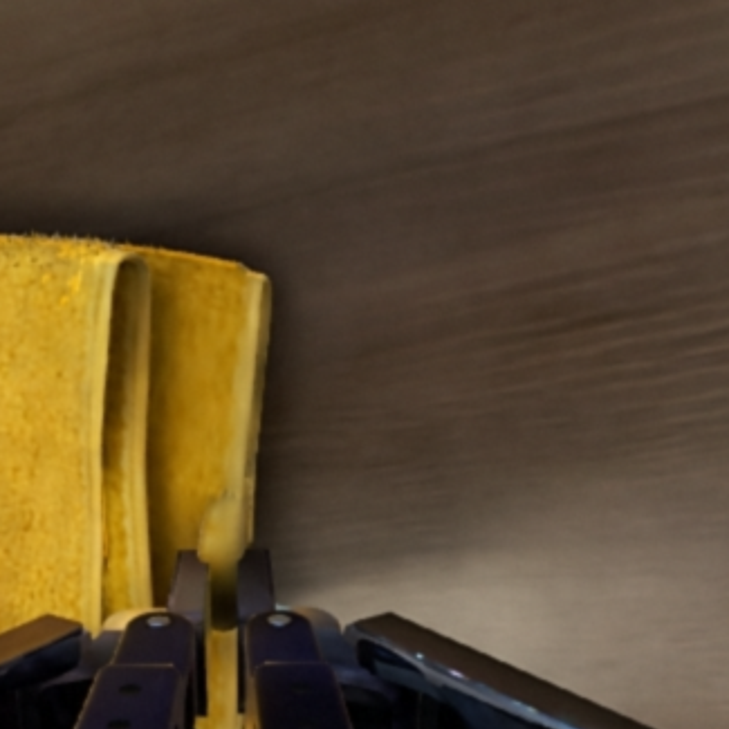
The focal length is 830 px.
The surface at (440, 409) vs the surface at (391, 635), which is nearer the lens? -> the surface at (391, 635)
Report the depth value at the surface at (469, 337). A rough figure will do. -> 19 centimeters
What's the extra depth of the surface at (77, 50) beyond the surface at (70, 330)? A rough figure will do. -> 3 centimeters
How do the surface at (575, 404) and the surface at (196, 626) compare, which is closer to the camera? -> the surface at (196, 626)
